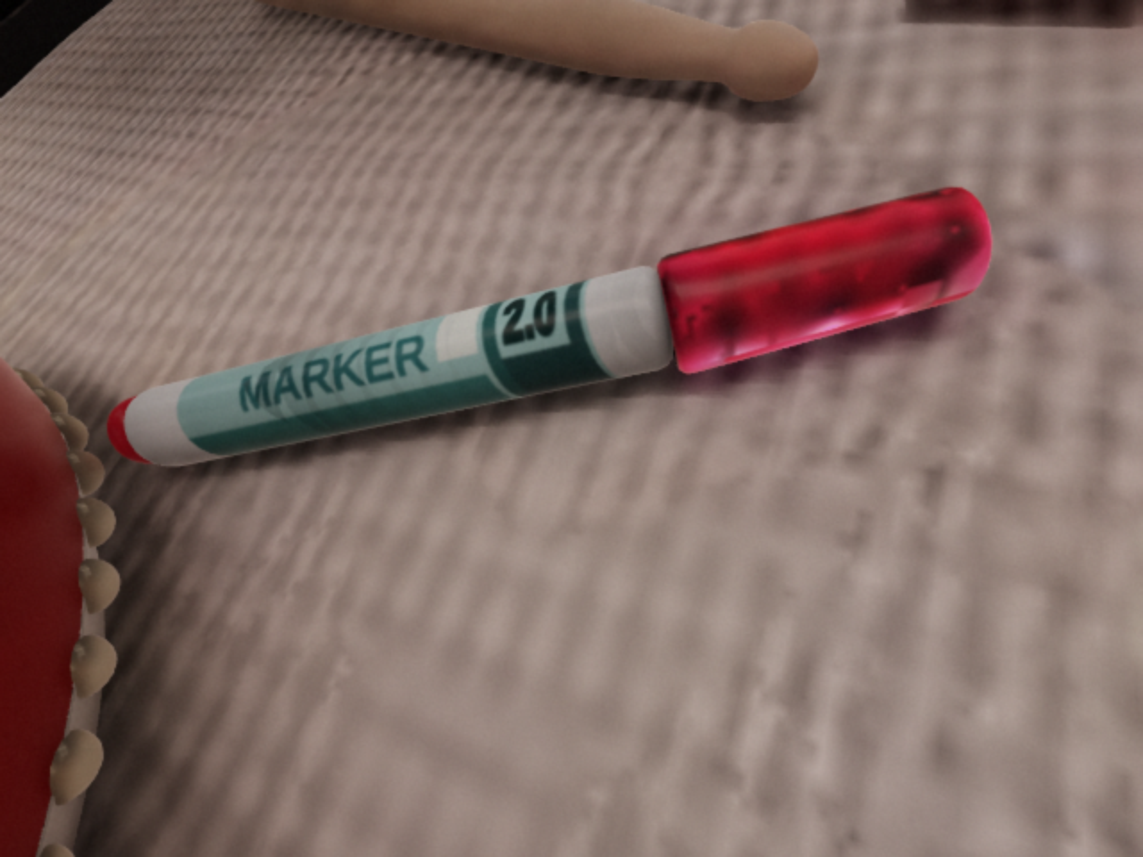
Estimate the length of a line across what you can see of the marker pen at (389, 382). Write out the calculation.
Actual size ≈ 1.6 cm
Edge pixels: (377, 332), (400, 422)
Size in the image = √((400 − 377)² + (422 − 332)²) = 93 px
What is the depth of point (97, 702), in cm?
8.6
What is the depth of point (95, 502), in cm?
9.0
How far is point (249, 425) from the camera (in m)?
0.09
